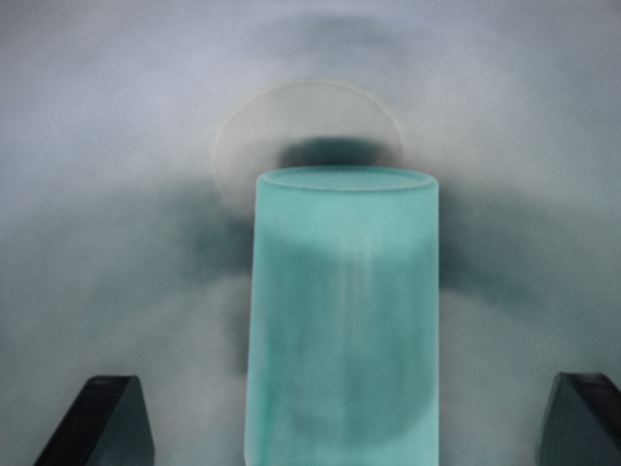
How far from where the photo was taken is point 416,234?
8.2 centimetres

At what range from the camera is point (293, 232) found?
8.1 cm

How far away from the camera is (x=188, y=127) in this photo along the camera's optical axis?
0.101 metres

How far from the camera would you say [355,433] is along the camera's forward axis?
0.281ft

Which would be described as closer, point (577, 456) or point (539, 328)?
point (577, 456)

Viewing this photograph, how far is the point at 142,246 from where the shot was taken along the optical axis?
115 millimetres

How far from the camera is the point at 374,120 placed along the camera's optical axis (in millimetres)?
105

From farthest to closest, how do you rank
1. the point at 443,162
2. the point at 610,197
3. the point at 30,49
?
the point at 443,162 > the point at 610,197 > the point at 30,49

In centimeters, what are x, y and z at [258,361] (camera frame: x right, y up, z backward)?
(-1.1, -2.7, -9.4)

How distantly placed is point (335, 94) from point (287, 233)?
0.121 feet

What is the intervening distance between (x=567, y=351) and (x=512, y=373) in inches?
0.61

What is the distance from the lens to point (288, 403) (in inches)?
3.47

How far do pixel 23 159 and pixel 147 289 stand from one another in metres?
0.050

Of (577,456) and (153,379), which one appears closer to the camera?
(577,456)

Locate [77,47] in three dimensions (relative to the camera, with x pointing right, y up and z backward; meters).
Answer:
(-0.035, 0.028, -0.067)

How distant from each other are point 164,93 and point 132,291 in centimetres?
5.4

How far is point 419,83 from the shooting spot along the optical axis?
9.5 cm

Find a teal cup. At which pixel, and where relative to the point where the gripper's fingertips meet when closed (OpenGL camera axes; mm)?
[313, 336], offset (-5, 9, -1)
